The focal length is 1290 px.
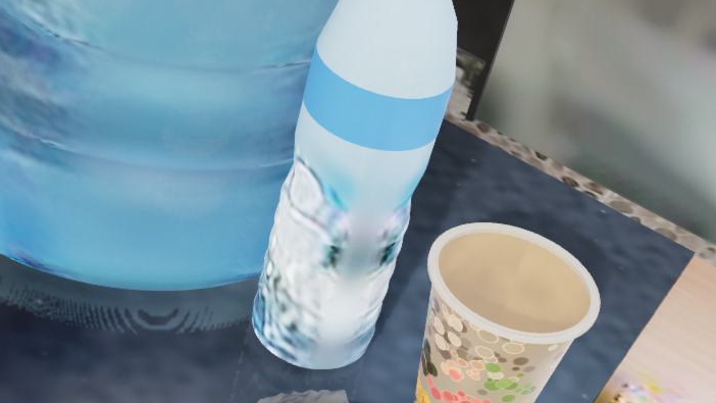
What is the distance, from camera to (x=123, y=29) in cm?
54.5

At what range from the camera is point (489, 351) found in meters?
0.552

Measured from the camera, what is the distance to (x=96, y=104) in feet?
1.859

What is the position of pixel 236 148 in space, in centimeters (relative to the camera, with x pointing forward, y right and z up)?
(59.2, -5.5, 2.4)

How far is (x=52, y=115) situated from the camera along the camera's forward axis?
574mm

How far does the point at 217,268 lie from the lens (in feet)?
2.085

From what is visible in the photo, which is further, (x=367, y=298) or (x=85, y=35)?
(x=367, y=298)

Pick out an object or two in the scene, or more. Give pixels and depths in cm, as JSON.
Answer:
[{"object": "drink cup", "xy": [526, 317], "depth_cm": 55.2}, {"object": "small water bottle", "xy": [324, 265], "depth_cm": 59.5}]

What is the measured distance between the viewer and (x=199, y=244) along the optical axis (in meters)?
0.620

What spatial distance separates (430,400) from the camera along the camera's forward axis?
0.592m

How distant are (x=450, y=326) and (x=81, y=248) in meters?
0.181

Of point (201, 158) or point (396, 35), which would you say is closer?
point (396, 35)

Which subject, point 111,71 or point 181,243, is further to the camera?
point 181,243

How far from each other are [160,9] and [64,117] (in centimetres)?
7.1

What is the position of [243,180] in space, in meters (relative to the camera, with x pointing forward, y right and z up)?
(0.611, -0.054, 0.010)

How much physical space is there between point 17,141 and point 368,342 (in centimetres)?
19.4

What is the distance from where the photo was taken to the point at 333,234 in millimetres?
585

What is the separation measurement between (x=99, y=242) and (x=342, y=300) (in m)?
0.117
